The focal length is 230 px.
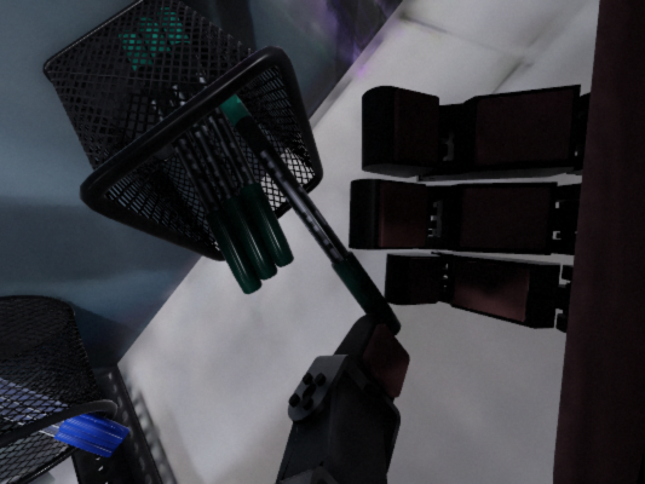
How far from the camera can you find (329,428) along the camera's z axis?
66 mm

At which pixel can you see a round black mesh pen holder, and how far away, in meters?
[3,333], 0.181 meters

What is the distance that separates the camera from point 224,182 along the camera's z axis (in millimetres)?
121

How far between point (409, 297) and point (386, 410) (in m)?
0.050

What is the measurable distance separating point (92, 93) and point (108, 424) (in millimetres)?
209

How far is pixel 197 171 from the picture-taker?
0.390ft

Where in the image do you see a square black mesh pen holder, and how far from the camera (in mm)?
(109, 73), 121 mm

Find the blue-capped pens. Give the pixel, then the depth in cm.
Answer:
(74, 432), 16.4 cm

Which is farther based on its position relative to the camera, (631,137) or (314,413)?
(314,413)

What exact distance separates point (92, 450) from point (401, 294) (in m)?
0.246

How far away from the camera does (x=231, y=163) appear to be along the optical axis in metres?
0.122

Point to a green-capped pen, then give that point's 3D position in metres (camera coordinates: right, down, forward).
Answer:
[268, 266], at (-0.029, 0.013, 0.126)

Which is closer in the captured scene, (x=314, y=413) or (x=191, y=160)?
(x=314, y=413)

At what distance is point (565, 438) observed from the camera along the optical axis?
13mm

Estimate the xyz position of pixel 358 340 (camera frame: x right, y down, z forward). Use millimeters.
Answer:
(16, 42, 97)

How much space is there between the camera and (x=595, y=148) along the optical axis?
0.038 ft

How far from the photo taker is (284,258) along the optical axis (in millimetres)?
127

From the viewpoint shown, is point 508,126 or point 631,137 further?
point 508,126

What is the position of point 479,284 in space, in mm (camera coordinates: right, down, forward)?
(77, 21, 110)

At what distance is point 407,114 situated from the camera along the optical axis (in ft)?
0.252

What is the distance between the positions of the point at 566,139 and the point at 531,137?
0.42 inches
